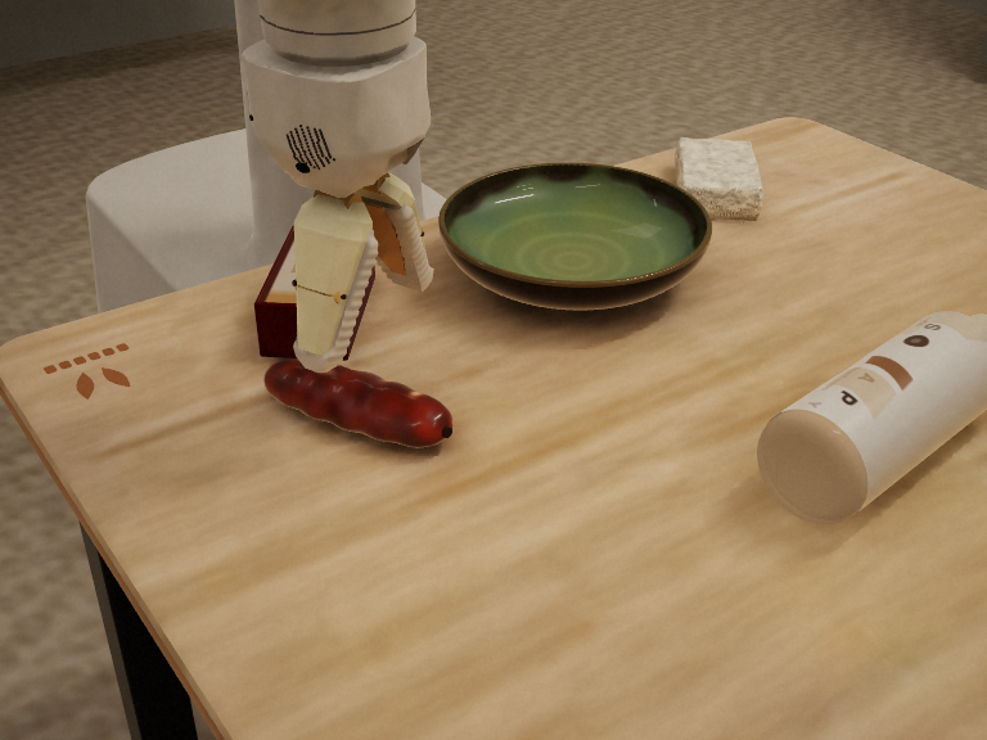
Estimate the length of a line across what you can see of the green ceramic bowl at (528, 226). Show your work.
Actual size ~ 19.9 cm
Edge pixels: (441, 236), (710, 236)
Size in pixels = 710 - 441 = 269 px
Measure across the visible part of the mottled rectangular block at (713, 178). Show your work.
Actual size ~ 7.2 cm
Edge pixels: (677, 177), (760, 181)
Size in pixels = sqrt((760 - 677)**2 + (181 - 177)**2) = 83 px
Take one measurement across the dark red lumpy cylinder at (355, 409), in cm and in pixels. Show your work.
Actual size ~ 3.9 cm
Edge pixels: (349, 431), (367, 372)
Size in pixels = sqrt((367 - 349)**2 + (431 - 372)**2) = 62 px
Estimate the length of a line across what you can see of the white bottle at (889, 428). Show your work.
Actual size ~ 6.7 cm
Edge pixels: (848, 366), (915, 466)
Size in pixels = sqrt((915 - 848)**2 + (466 - 366)**2) = 120 px
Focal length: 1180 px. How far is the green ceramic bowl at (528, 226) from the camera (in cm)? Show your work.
Distance from the camera = focal length * actual size / size in pixels = 1180 * 19.9 / 269 = 87.3 cm
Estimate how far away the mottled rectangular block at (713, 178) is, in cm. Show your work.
Distance from the camera = focal length * actual size / size in pixels = 1180 * 7.2 / 83 = 102.4 cm
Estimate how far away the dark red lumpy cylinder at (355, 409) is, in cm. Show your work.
Distance from the camera = focal length * actual size / size in pixels = 1180 * 3.9 / 62 = 74.2 cm
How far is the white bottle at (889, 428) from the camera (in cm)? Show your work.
Distance from the camera = focal length * actual size / size in pixels = 1180 * 6.7 / 120 = 65.9 cm
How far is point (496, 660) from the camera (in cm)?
56.9
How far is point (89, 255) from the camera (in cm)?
188.7
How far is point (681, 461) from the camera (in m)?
0.70
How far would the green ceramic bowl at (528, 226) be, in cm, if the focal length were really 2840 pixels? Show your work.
Distance from the camera = focal length * actual size / size in pixels = 2840 * 19.9 / 269 = 210.1 cm
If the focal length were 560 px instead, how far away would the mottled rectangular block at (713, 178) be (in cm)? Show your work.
Distance from the camera = focal length * actual size / size in pixels = 560 * 7.2 / 83 = 48.6 cm
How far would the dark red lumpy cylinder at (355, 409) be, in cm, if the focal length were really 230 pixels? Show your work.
Distance from the camera = focal length * actual size / size in pixels = 230 * 3.9 / 62 = 14.5 cm
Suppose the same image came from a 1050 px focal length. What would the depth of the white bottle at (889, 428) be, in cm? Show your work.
Distance from the camera = focal length * actual size / size in pixels = 1050 * 6.7 / 120 = 58.6 cm
